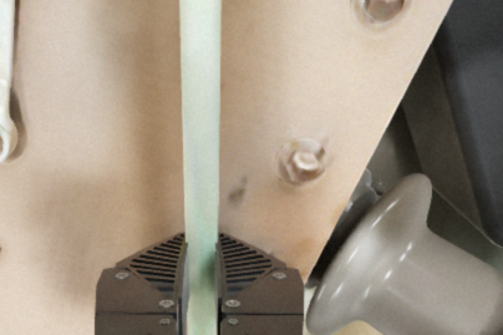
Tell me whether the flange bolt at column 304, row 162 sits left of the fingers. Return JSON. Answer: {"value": false}
